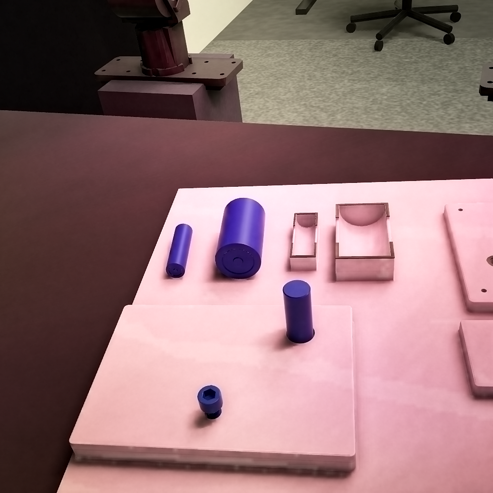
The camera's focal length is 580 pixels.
Query: I'm about to grab the thin blue cylinder at x=183, y=240. How wide is it? Give it in inches.
Result: 0.5
Query: Could you tell me whether the small blue bolt would fit into a gap 1 inch wide? Write 1 for yes and 0 for no.
Result: 1
Query: Do you think the blue cylinder at x=296, y=299 or the large blue cylinder at x=232, y=241 is closer to the camera?
Result: blue cylinder
Query: In this picture, how far from the camera is the small blue bolt? Give it in inches.
Result: 12.0
